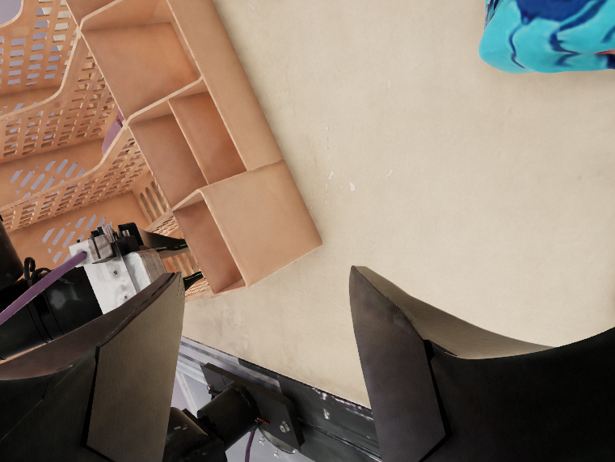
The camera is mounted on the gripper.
> Is pixel (225, 204) at a shallower depth than pixel (583, 57)?
no
> How far does the camera sit from pixel (44, 178)? [centimeters] Digits only.
56
> For this image, is the orange compartment basket @ (214, 118) less than 100 cm away from the camera?
yes
> What depth would a depth sensor at the camera report for pixel (1, 356)? [centimeters] Digits only.
33
> Camera-to-pixel (219, 64) range? [centimeters] Digits only.
37
